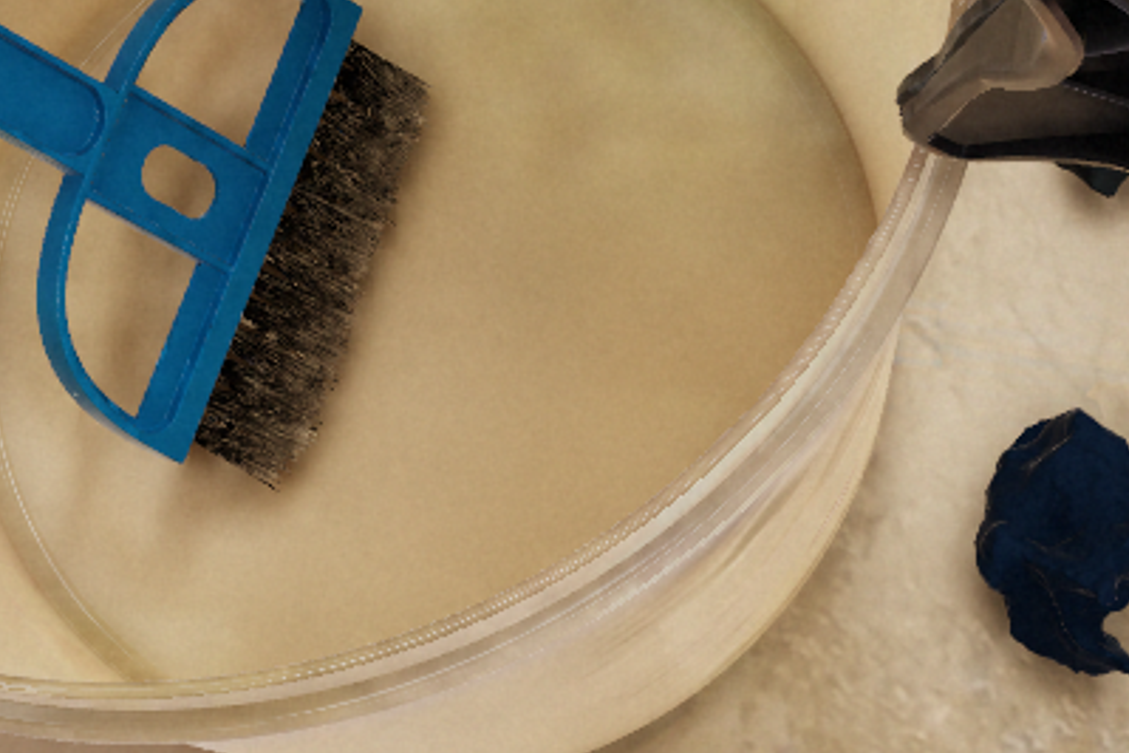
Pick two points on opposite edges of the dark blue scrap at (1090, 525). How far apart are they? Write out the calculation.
True size ≈ 4.8 cm
Opposite edges: (1031, 650), (1128, 445)
Size in the image = √((1128 - 1031)² + (650 - 445)²) = 227 px
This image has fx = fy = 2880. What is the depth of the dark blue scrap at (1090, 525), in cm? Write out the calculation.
Distance = focal length × true size / size in the image = 2880 × 4.8 / 227 = 60.9 cm
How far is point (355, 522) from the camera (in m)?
0.63
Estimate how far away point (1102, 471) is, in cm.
59.8
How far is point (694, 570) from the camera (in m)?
0.45
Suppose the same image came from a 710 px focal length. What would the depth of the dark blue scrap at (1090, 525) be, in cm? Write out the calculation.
Distance = focal length × true size / size in the image = 710 × 4.8 / 227 = 15.0 cm
